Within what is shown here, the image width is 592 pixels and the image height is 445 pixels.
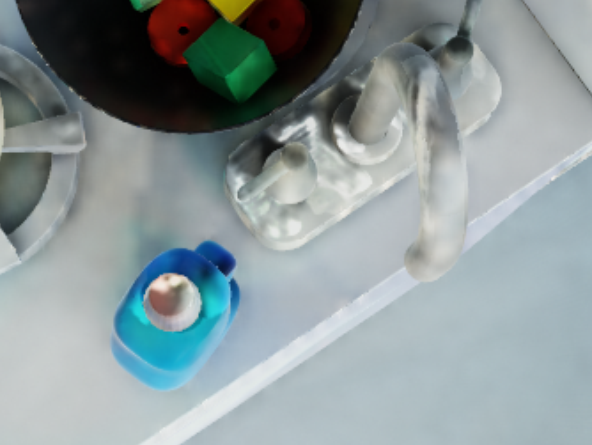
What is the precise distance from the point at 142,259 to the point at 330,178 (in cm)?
10.7

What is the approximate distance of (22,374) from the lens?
0.598 metres

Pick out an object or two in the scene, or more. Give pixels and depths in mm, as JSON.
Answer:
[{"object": "blue bottle", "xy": [192, 346], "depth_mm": 513}]

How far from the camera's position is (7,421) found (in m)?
0.592

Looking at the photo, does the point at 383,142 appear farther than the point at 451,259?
Yes

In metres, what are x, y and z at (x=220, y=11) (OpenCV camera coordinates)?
(-0.038, -0.106, 0.595)

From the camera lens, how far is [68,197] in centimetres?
60.8

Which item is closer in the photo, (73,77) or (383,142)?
(73,77)

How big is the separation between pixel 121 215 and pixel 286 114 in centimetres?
10.4

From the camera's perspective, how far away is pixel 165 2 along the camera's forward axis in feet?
1.991

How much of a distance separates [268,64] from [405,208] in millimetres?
110

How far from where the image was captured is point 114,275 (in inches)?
24.11

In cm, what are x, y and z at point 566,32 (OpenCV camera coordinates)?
(14.5, -10.2, 64.2)

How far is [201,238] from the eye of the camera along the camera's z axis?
620mm

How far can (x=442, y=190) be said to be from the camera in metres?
0.470

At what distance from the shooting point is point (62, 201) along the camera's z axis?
1.989 ft

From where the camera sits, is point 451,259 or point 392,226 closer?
point 451,259

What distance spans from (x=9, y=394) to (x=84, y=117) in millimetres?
152
